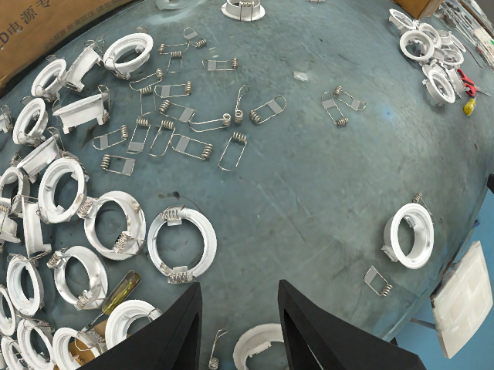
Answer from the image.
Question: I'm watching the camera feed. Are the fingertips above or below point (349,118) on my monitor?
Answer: below

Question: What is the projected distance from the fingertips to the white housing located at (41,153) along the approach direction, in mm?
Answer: 84mm

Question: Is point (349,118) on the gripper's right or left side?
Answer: right

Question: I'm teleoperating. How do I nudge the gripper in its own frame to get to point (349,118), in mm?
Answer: right by 124mm; up by 81mm; forward by 145mm

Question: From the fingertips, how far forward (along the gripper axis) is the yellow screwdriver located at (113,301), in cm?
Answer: 3.9cm

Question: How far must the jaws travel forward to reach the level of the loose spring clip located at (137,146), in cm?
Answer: 12.2cm

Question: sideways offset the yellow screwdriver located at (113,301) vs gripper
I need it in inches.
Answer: left by 4.3in

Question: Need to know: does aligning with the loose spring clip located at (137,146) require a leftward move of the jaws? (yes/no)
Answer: yes

